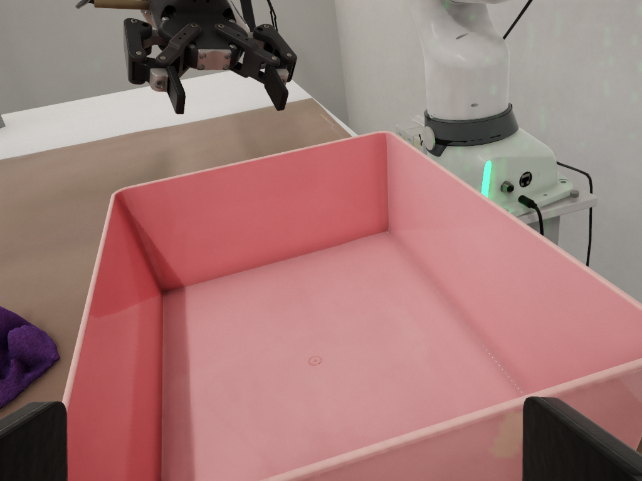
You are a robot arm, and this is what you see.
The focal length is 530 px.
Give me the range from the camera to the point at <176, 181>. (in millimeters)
444 millimetres
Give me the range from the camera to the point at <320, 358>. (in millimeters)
366 millimetres
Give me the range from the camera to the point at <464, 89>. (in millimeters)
692 millimetres
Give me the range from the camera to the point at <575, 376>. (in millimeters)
269 millimetres
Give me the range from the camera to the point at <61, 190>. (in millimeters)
769 millimetres
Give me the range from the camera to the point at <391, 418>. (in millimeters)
313 millimetres
